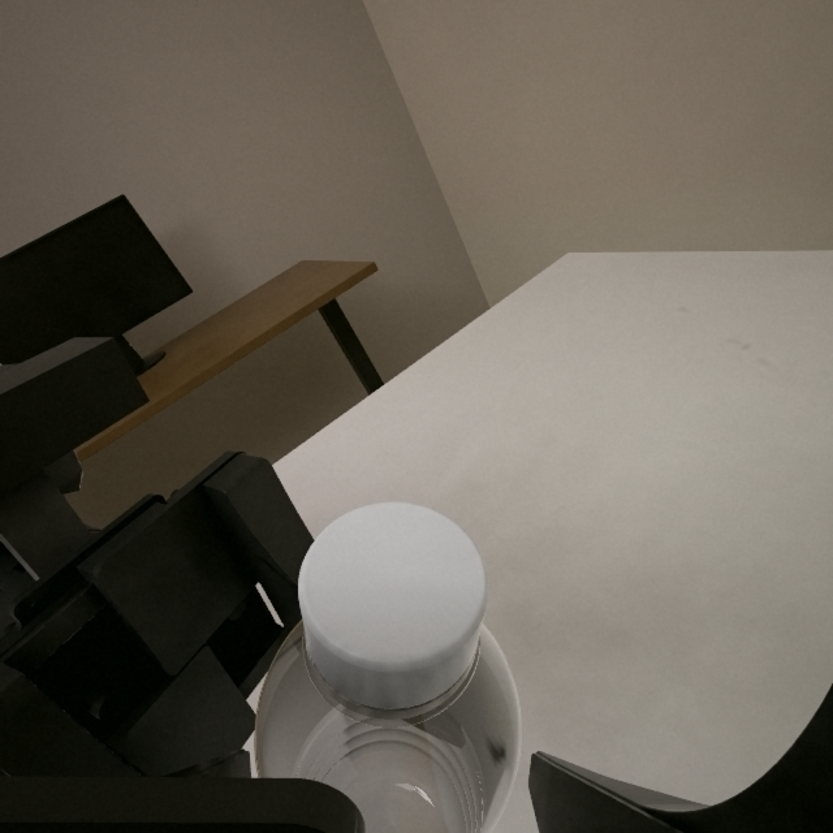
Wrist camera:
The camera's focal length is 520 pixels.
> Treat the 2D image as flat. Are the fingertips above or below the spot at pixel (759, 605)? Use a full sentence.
The fingertips appear below the spot at pixel (759, 605) in the 2D image.
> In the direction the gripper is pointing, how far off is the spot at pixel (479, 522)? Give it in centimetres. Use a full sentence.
Looking down the gripper's axis, the fingertips are behind the spot at pixel (479, 522) by 30.0 centimetres.
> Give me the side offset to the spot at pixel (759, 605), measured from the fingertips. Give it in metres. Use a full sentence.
The side offset from the fingertips to the spot at pixel (759, 605) works out to 0.207 metres to the right.
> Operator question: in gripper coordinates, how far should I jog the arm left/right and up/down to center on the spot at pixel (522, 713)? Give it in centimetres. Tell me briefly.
Go 7.3 centimetres to the right and 12.8 centimetres down.
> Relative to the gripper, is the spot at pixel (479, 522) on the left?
No.
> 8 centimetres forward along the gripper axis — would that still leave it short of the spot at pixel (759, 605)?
Yes.
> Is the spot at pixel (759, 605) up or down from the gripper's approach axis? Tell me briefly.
Move down.
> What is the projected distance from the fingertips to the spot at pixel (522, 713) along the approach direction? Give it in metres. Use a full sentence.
The remaining forward travel before the fingers are even with the spot at pixel (522, 713) is 0.138 metres.
